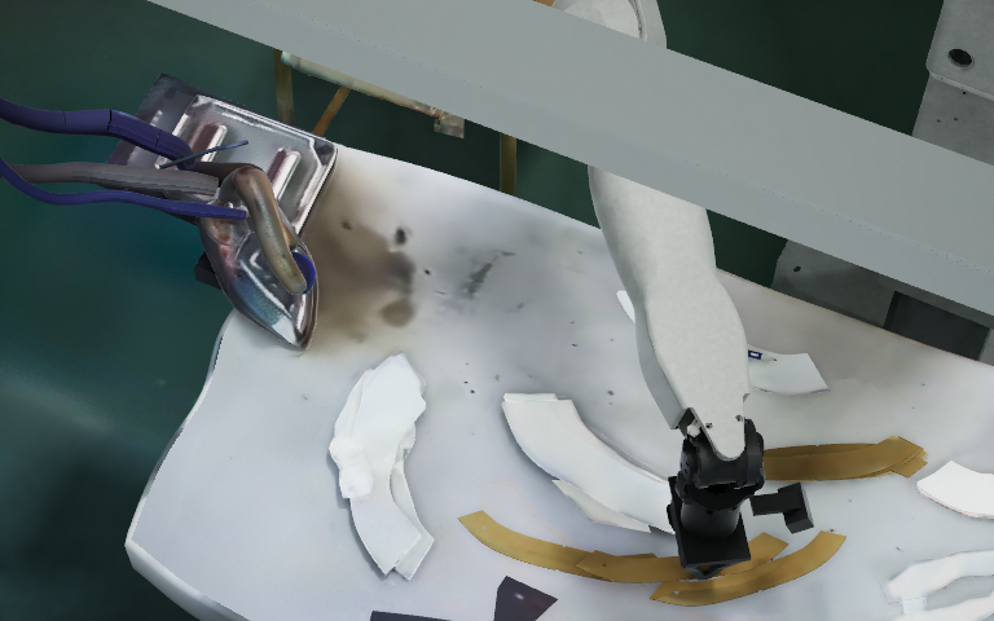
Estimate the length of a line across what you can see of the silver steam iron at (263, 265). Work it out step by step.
True size: about 23.6 cm
Opposite edges: (211, 161), (304, 347)
Size in pixels = sqrt((304 - 211)^2 + (347 - 161)^2) = 208 px
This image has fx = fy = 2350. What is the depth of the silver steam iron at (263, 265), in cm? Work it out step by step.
Distance from the camera = focal length * true size / size in pixels = 2350 * 23.6 / 208 = 266.6 cm
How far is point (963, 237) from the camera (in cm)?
129.2
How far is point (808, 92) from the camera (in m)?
3.840
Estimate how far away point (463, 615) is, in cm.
242.1
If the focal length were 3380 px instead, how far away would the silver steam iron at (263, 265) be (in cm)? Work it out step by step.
Distance from the camera = focal length * true size / size in pixels = 3380 * 23.6 / 208 = 383.5 cm
